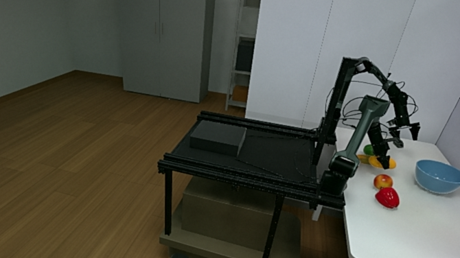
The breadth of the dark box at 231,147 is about 0.27 m.
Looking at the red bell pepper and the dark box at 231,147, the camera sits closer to the red bell pepper.
